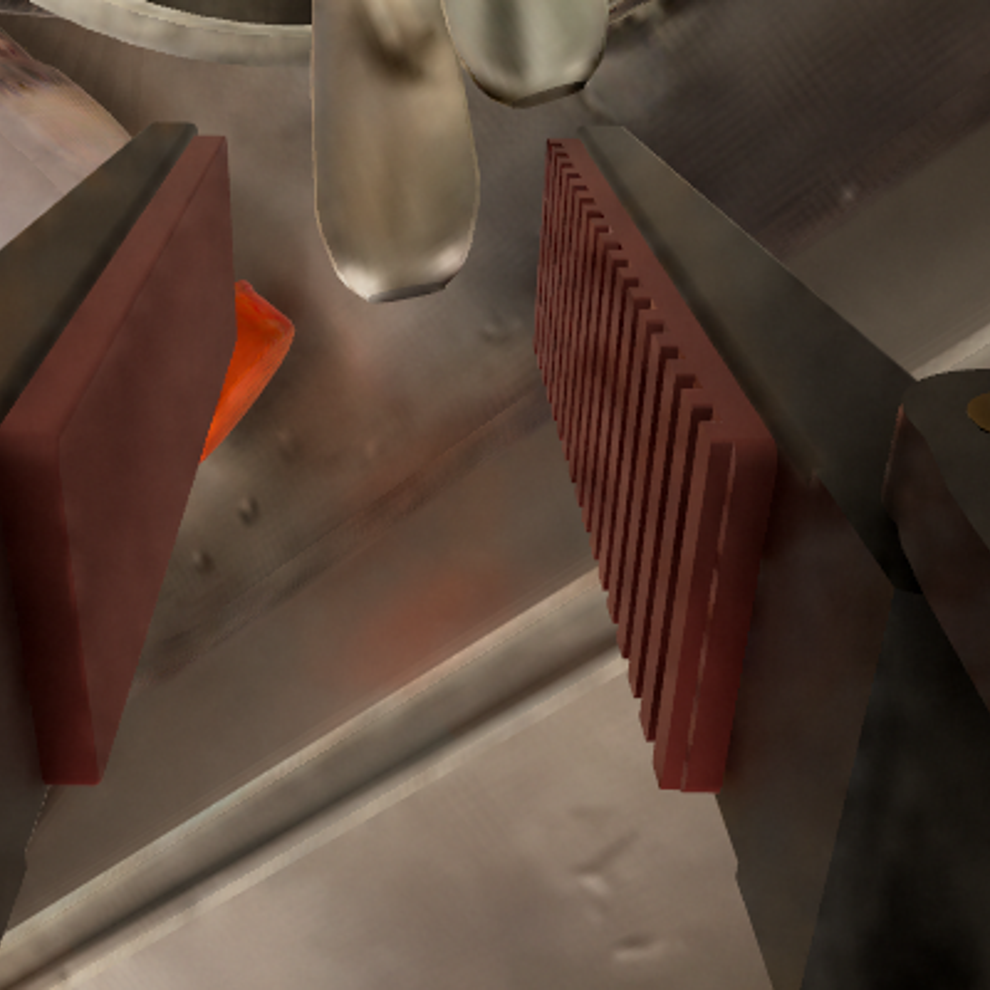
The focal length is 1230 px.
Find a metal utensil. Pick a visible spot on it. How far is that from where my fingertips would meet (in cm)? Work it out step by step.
Where the fingertips would meet: pixel (385, 248), depth ≈ 12.2 cm
Metal utensil: pixel (365, 73), depth ≈ 12.7 cm
Ahead = object depth - fingertip depth = 12.7 - 12.2 = 0.5 cm
Right of the fingertips ≈ -0.2 cm
Down from the fingertips ≈ -1.9 cm
Distance = √(ahead² + right² + down²) = √(0.5² + (-0.2)² + (-1.9)²) = 2.0 cm
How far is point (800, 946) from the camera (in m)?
0.054
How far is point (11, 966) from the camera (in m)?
0.210
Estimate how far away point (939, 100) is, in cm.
23.5
